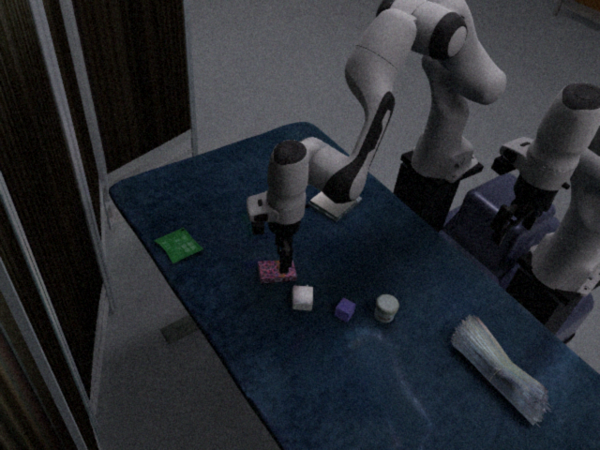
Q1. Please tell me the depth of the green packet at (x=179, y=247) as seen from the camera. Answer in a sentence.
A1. The z-distance from the camera to the green packet at (x=179, y=247) is 1.46 m.

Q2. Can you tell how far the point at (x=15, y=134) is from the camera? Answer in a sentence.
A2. The range from the camera to the point at (x=15, y=134) is 1.18 m.

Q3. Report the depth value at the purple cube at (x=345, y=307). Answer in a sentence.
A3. The camera depth at the purple cube at (x=345, y=307) is 1.33 m.

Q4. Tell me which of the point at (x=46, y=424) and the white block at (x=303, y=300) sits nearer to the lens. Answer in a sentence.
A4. Checking the point at (x=46, y=424) against the white block at (x=303, y=300), the one with less depth is the point at (x=46, y=424).

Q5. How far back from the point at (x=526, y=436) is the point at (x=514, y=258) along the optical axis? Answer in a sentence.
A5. Seen from the camera, the point at (x=514, y=258) lies further off than the point at (x=526, y=436) by about 0.51 m.

